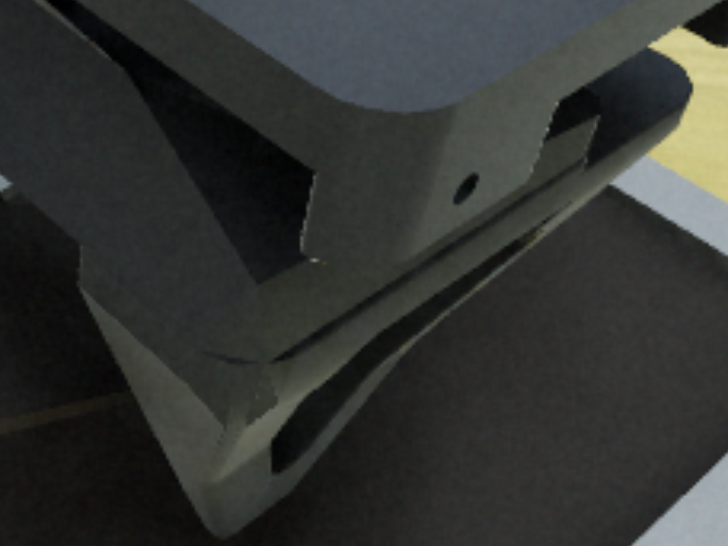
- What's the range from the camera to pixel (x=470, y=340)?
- 20.8 cm
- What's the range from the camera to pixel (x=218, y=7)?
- 7.5 cm
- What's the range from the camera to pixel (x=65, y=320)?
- 13.2 cm
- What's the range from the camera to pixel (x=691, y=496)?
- 18.8 cm
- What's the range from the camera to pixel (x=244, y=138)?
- 9.1 cm
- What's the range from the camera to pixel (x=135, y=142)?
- 9.1 cm
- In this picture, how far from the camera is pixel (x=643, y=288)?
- 22.2 cm
